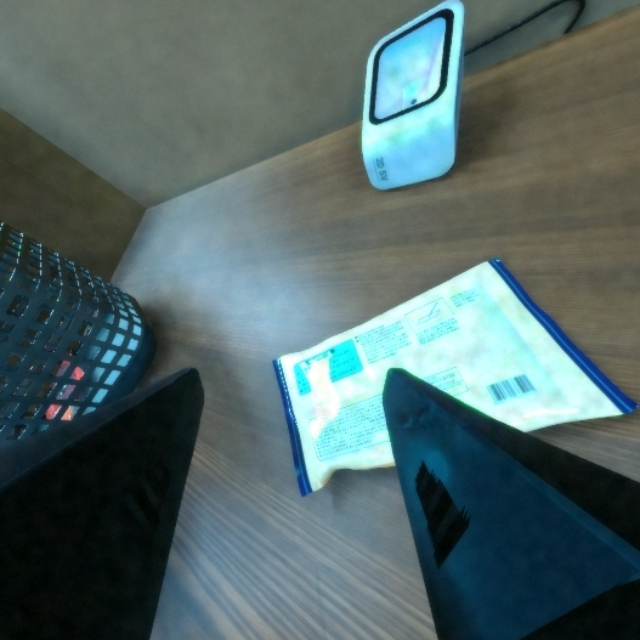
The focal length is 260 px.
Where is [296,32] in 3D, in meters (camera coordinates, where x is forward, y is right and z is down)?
(0.351, -0.035, -0.347)

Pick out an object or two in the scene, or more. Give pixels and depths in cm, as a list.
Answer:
- barcode scanner (420, 86): 31.2 cm

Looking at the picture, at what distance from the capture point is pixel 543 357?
18.7 cm

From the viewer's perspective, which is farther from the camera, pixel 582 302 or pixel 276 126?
pixel 276 126

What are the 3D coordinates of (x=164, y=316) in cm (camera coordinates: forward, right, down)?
(48.2, -31.0, -0.3)

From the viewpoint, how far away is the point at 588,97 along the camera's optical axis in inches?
10.76

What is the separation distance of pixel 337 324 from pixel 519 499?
258mm

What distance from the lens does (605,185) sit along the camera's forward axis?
0.769ft

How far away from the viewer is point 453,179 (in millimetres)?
303

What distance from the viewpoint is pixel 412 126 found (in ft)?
0.920

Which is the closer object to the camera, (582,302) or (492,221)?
(582,302)

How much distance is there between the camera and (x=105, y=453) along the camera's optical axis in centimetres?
3.9

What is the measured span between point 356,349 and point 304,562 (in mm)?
190

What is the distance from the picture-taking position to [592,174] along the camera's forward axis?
24.2 cm

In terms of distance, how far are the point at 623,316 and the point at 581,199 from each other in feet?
0.338

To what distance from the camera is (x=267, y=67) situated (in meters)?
0.390

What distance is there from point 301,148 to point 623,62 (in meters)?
0.369
